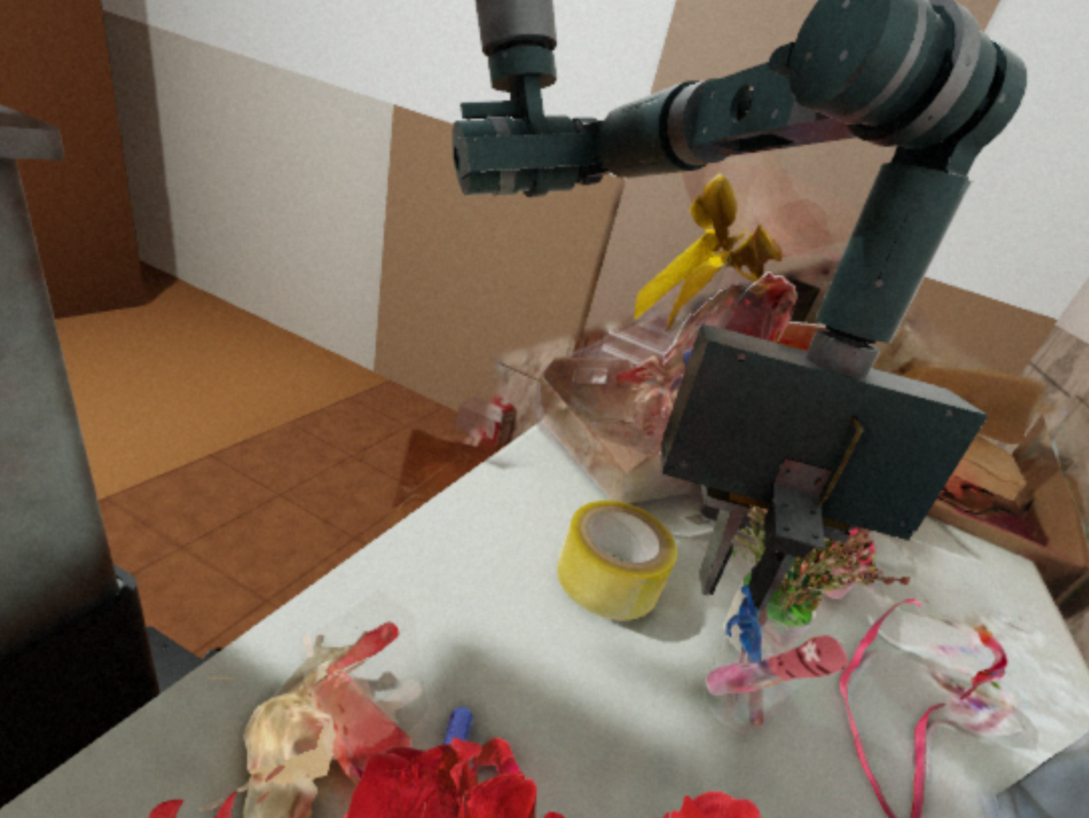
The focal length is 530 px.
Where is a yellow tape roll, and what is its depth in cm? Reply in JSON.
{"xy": [641, 567], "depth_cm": 52.9}
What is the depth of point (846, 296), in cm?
27.1
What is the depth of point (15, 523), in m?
0.34
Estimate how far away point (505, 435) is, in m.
2.21
